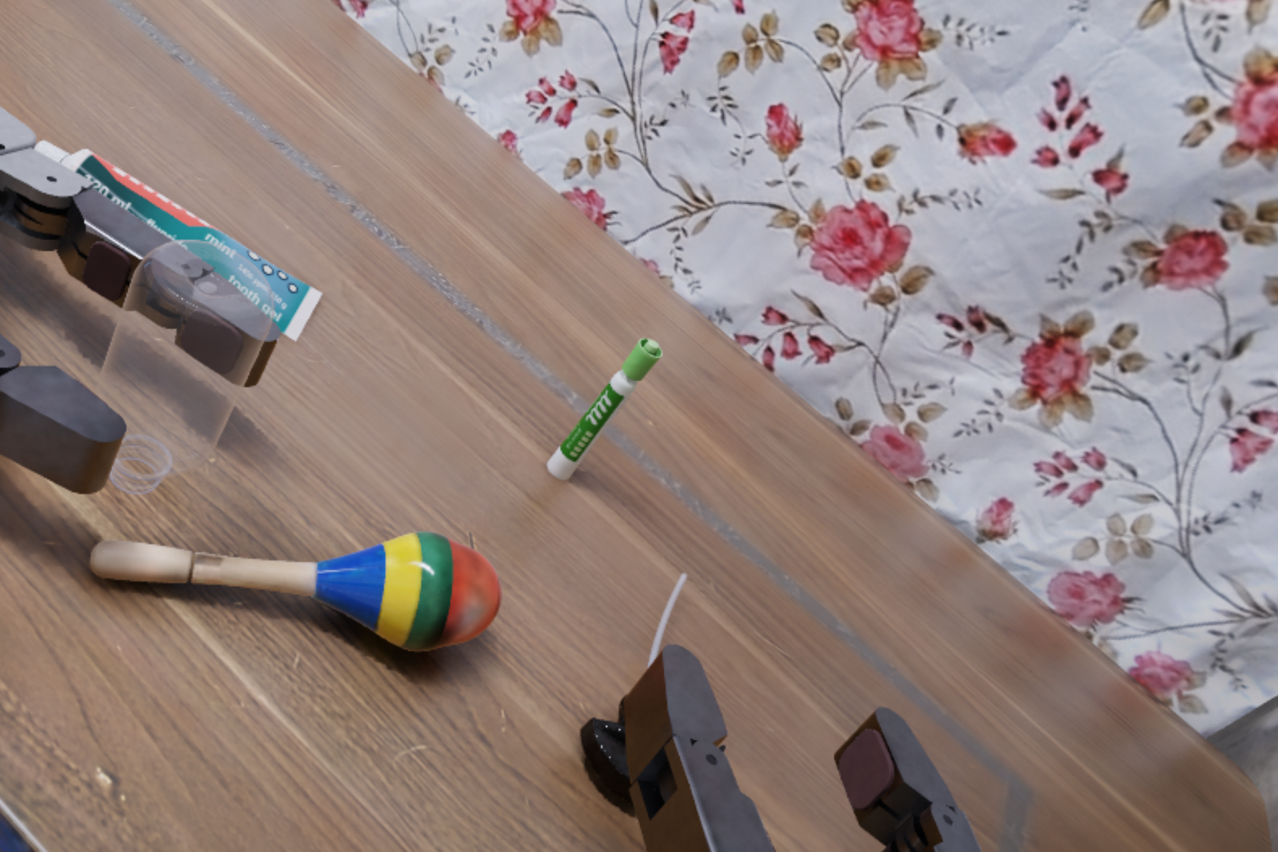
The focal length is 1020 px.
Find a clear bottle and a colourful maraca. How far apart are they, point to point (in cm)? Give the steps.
Clear bottle: at (172, 386), depth ≈ 44.2 cm
Colourful maraca: at (412, 613), depth ≈ 49.6 cm
Difference in the image plane ≈ 14.5 cm
Depth difference = 49.6 − 44.2 = 5.4 cm
Distance = √(difference in the image plane² + depth difference²) = √(14.5² + 5.4²) = 15.5 cm
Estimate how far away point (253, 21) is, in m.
0.949
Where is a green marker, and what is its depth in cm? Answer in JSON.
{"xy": [606, 412], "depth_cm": 66.1}
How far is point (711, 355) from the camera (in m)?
0.943
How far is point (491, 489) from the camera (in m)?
0.654
